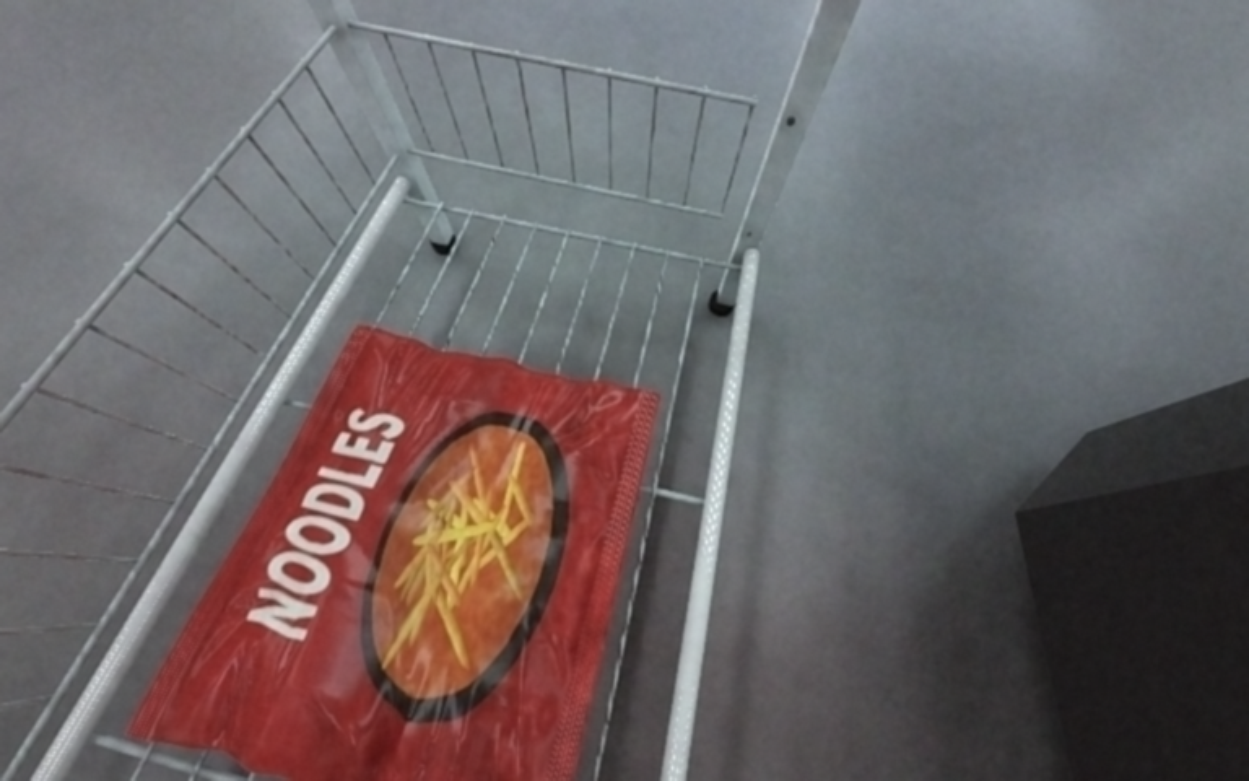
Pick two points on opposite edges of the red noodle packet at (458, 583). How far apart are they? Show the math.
Real size ≈ 17.9 cm
Edge pixels: (241, 533), (609, 618)
Size in pixels = √((609 - 241)² + (618 - 533)²) = 378 px
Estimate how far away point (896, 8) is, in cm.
57.8
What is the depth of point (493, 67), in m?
0.505
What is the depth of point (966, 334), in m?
0.379
